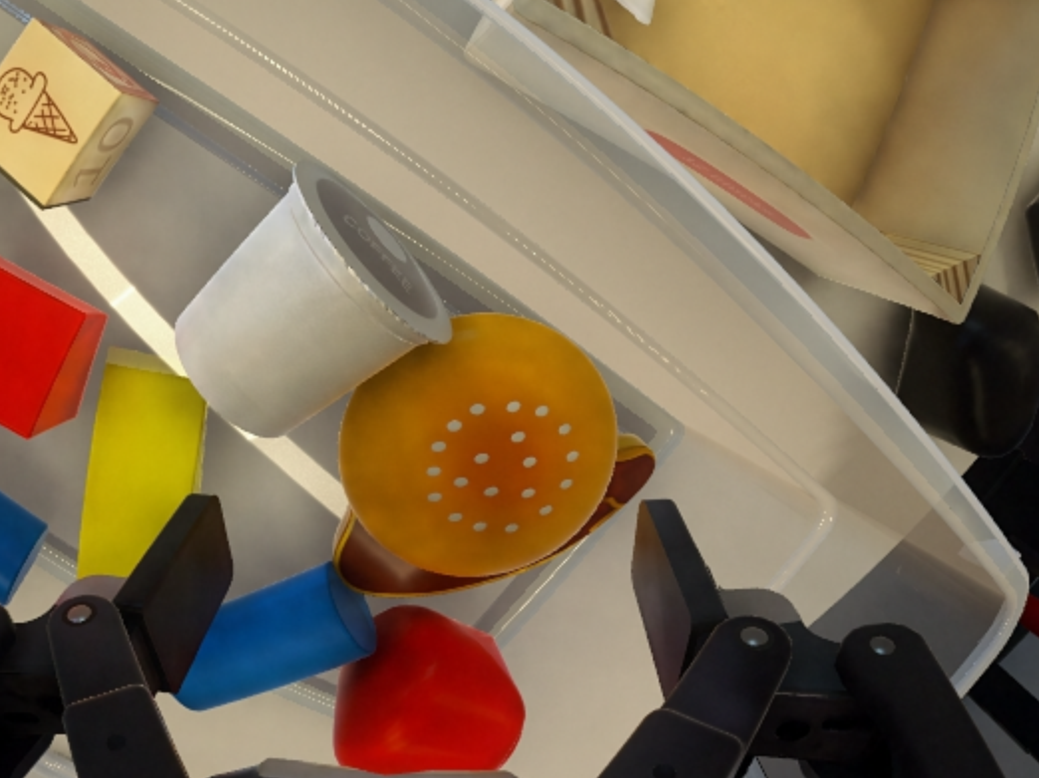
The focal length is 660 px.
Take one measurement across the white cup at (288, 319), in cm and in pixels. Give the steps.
Actual size ≈ 5.4 cm
Edge pixels: (198, 391), (395, 235)
Size in pixels = sqrt((395 - 198)^2 + (391 - 235)^2) = 251 px
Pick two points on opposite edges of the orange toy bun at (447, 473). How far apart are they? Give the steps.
Actual size ≈ 6.8 cm
Edge pixels: (368, 531), (595, 368)
Size in pixels = sqrt((595 - 368)^2 + (531 - 368)^2) = 279 px
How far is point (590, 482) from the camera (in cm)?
15.8
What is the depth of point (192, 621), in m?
0.103
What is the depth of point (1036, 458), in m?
1.351
